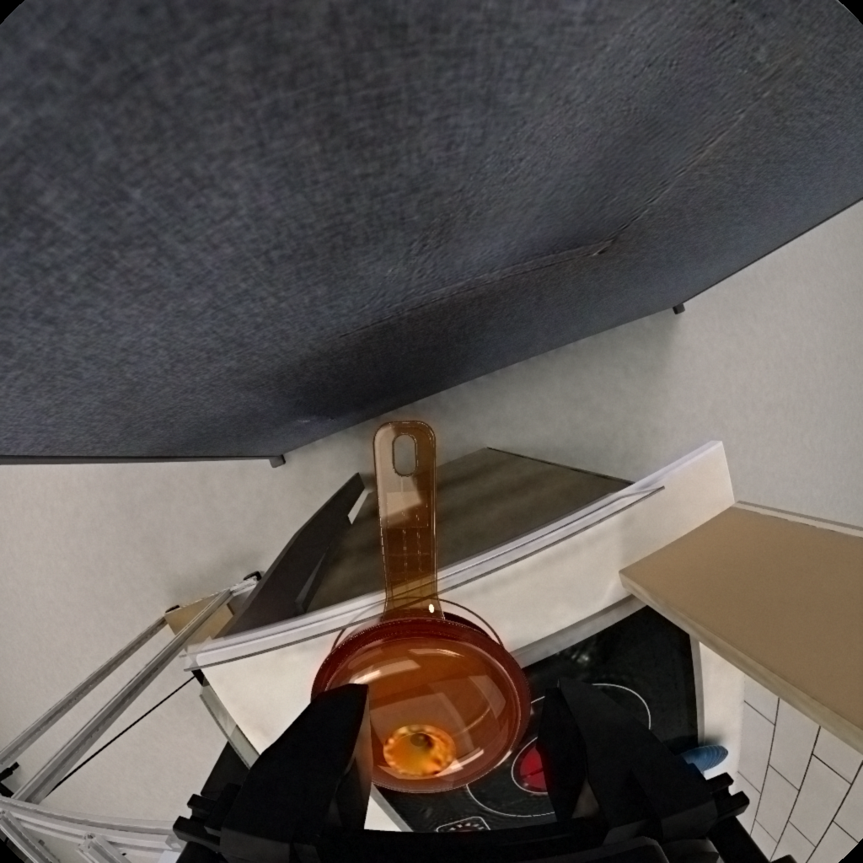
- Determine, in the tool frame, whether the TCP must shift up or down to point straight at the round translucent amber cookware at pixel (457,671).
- down
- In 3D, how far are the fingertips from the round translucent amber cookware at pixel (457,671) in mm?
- 41 millimeters
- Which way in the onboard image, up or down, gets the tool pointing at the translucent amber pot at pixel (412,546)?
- up
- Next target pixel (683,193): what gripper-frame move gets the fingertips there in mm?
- right by 170 millimeters; up by 233 millimeters; forward by 138 millimeters
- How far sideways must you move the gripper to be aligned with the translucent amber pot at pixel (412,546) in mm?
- left by 13 millimeters
